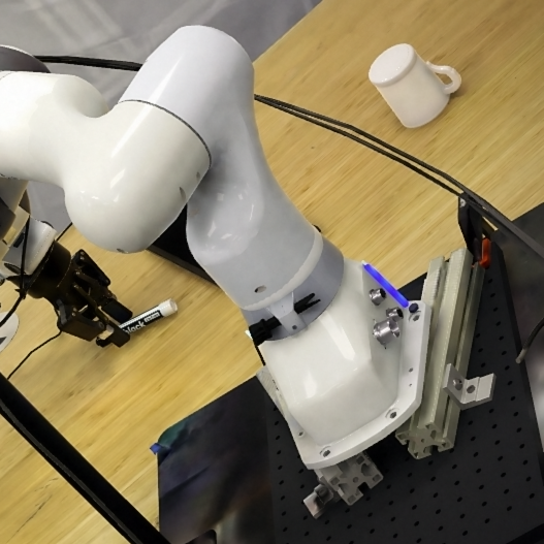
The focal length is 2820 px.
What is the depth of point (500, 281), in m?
2.946
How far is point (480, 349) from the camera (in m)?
2.887
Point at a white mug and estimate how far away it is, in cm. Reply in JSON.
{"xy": [395, 78], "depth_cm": 347.2}
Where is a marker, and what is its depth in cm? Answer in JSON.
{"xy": [139, 322], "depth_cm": 358.6}
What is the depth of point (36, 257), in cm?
344.4
